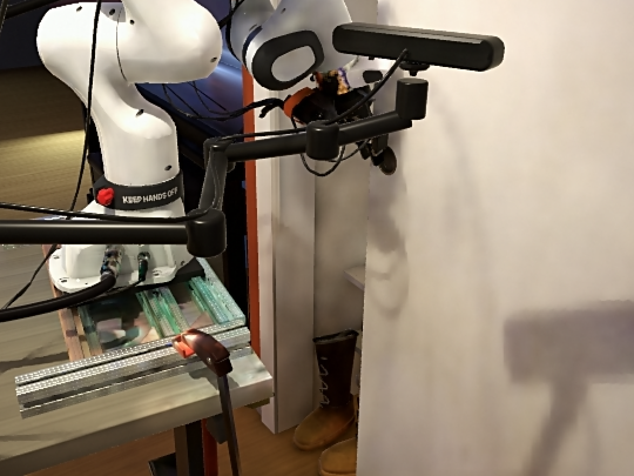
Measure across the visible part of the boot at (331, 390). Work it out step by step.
Actual span ≈ 31.5 cm
Edges: (320, 447), (343, 331)
Span in pixels = √((343 - 320)² + (447 - 331)²) = 118 px
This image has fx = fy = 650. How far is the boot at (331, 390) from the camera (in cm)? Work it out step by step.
Depth = focal length · actual span / span in pixels = 650 · 31.5 / 118 = 173.5 cm
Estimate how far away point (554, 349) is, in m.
0.919
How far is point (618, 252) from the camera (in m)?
0.801
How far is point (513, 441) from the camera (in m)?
1.028
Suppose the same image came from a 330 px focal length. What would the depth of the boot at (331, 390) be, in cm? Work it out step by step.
Depth = focal length · actual span / span in pixels = 330 · 31.5 / 118 = 88.1 cm
